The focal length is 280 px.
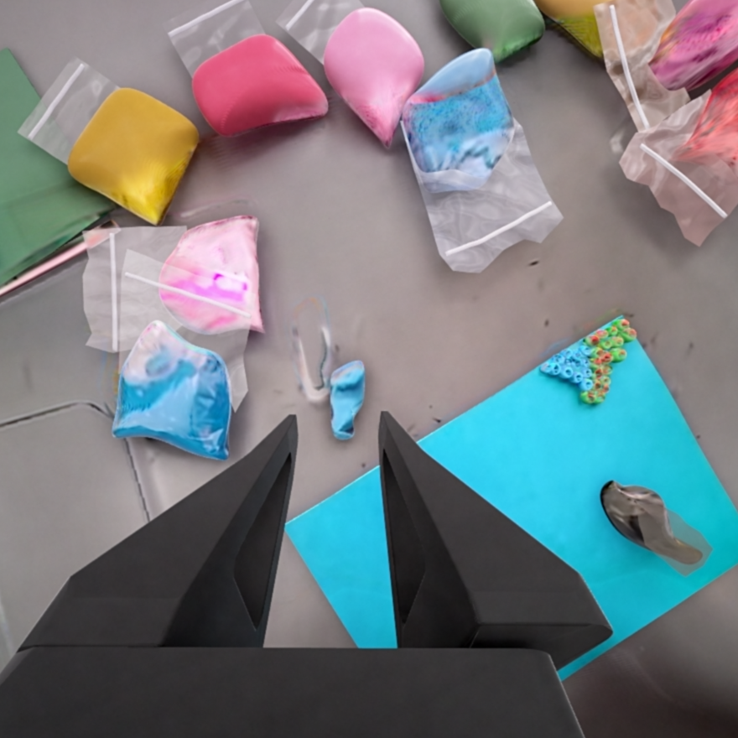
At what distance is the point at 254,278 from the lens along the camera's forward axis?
13.5 cm

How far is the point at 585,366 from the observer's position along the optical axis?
0.157 m

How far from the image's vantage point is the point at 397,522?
93 mm

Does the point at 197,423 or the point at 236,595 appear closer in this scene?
the point at 236,595

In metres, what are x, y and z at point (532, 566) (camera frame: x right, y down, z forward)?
(0.025, 0.030, 0.045)

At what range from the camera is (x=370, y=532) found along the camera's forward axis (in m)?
0.150

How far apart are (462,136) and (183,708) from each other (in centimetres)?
19.3

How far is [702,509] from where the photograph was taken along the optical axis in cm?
16.7

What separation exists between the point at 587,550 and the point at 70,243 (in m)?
0.310

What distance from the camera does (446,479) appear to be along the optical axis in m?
0.067

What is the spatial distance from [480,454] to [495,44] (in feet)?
0.686

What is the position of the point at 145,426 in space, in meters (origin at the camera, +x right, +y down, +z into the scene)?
(-0.101, 0.026, 0.121)

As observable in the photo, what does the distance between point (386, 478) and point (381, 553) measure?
0.251ft

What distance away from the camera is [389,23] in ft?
0.448

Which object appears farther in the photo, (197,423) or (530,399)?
(530,399)

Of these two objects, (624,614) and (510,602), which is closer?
(510,602)

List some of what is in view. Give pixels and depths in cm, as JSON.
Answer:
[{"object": "magenta clay bag", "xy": [671, 59], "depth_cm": 14.8}, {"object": "red clay bag", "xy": [718, 168], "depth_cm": 15.5}, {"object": "crimson clay bag", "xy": [238, 77], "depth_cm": 12.8}, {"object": "golden clay bag", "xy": [116, 153], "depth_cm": 12.3}, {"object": "light blue clay bag", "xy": [450, 113], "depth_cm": 13.5}]

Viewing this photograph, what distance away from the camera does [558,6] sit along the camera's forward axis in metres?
0.153
